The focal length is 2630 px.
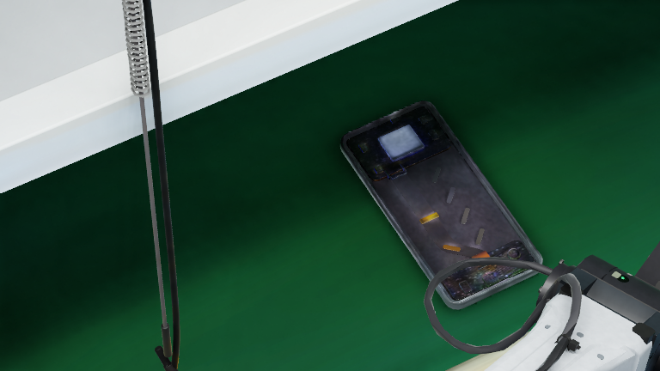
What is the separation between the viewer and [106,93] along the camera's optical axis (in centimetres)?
137.5

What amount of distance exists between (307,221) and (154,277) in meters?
0.12

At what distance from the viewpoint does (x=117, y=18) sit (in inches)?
55.33

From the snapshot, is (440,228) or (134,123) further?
(440,228)

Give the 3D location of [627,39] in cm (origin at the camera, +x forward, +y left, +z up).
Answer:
(203.4, -23.1, 11.4)

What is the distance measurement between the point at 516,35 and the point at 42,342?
1.468ft

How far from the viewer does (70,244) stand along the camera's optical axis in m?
1.93

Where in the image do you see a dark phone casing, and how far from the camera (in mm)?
(452, 204), 1939 mm

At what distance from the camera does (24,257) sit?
192.5 cm

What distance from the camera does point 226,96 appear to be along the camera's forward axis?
4.645 feet

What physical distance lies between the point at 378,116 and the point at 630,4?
0.23 metres

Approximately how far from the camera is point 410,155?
6.441 feet

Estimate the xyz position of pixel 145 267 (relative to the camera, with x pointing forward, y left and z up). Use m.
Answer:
(1.917, 0.135, -0.060)

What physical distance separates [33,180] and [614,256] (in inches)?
17.14

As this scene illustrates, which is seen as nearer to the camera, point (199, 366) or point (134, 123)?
point (134, 123)

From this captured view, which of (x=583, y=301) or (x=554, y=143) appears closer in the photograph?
(x=583, y=301)

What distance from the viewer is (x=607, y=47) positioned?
6.658ft

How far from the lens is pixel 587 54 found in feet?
6.65
